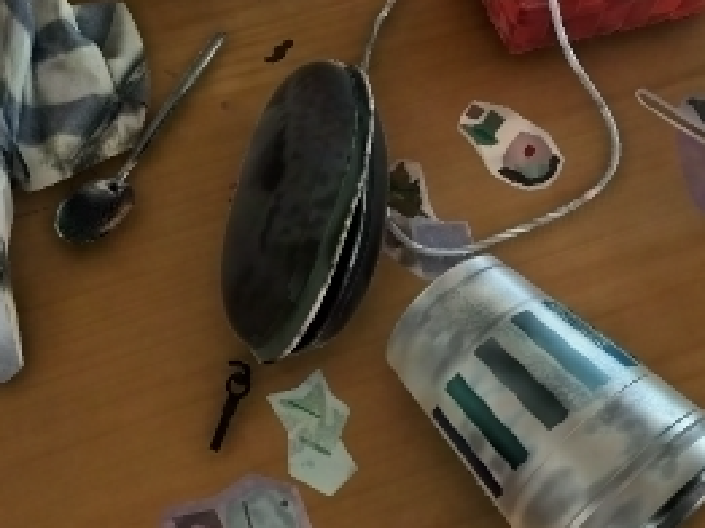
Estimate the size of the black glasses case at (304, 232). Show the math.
Real span ≈ 14.5 cm
Edge pixels: (275, 363), (342, 64)
Span in the image = √((342 - 275)² + (363 - 64)²) = 306 px
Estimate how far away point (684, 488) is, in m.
0.30
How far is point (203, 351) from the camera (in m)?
0.43
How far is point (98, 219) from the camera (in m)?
0.47
